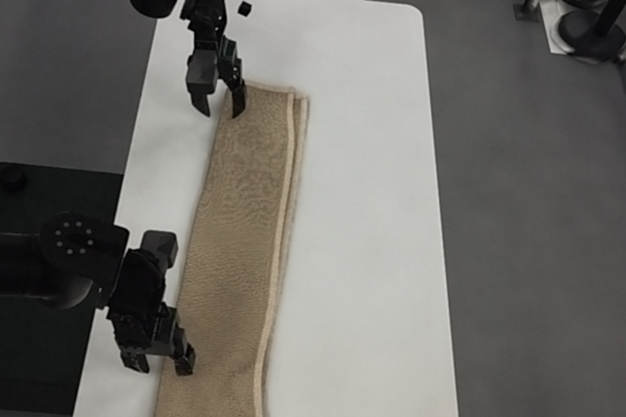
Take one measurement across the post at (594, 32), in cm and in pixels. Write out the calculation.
Physical size ≈ 31.2 cm
Edges: (550, 32), (624, 32)
Size in pixels = 624 - 550 = 74 px
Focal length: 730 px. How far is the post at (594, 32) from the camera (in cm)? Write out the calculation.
Distance = focal length × physical size / size in pixels = 730 × 31.2 / 74 = 307.8 cm
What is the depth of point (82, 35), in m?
2.689
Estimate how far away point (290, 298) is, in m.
1.249
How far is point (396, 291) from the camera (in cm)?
127.3
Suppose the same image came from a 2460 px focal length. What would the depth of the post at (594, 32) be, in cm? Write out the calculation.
Distance = focal length × physical size / size in pixels = 2460 × 31.2 / 74 = 1037.2 cm
